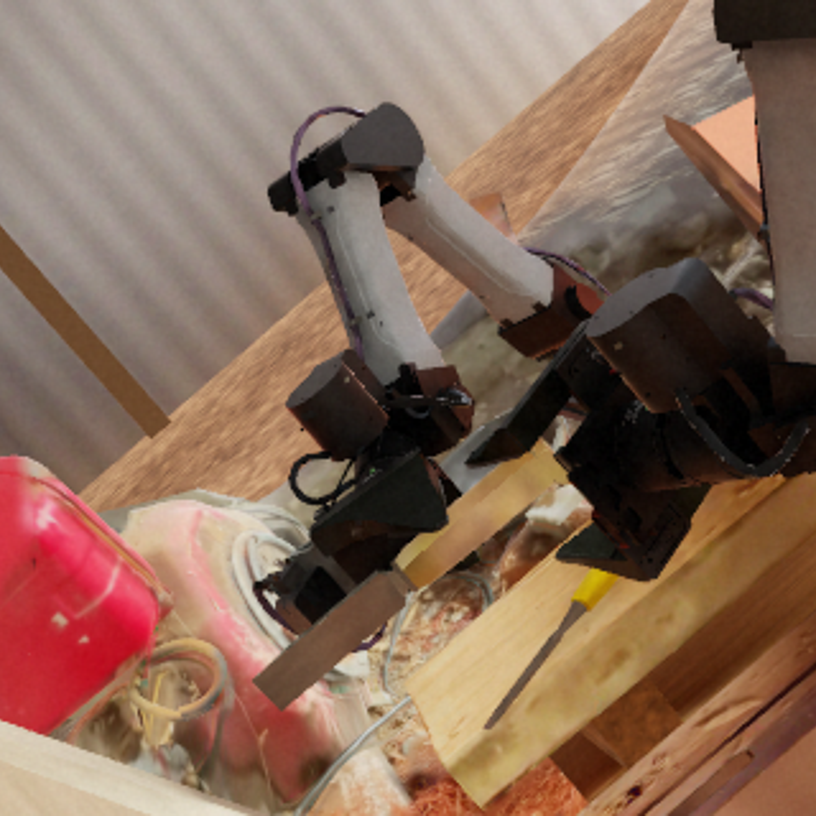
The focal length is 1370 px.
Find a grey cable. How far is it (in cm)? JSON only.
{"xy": [322, 781], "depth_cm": 153.9}
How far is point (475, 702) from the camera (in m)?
1.119
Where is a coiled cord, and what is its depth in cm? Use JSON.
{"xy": [161, 651], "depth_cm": 143.9}
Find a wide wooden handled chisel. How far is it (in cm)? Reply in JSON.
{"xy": [355, 608], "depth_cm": 90.6}
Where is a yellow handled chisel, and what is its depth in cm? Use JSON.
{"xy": [587, 592], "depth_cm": 110.9}
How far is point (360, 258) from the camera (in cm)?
112.5
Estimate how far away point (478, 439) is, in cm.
203.3
